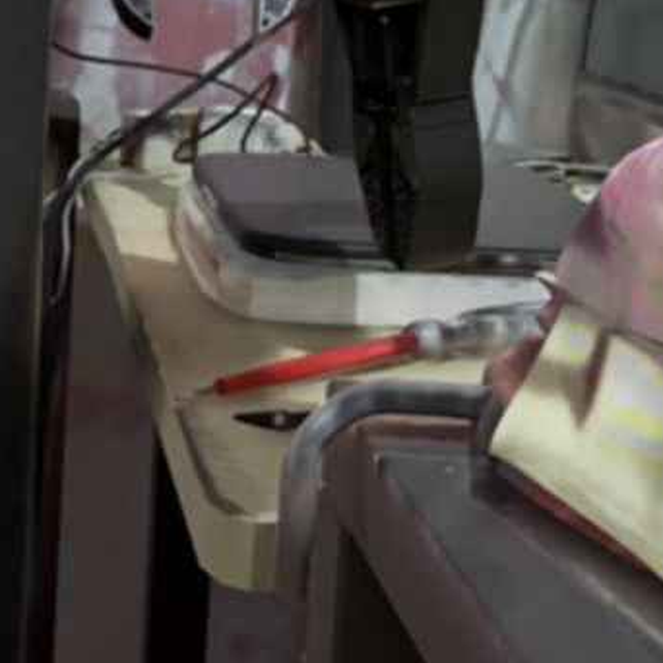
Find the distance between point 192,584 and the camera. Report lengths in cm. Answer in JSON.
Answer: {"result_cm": 137.4}
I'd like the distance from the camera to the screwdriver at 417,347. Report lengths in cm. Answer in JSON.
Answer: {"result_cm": 79.6}
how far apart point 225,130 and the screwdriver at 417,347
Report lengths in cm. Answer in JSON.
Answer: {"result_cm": 51.2}
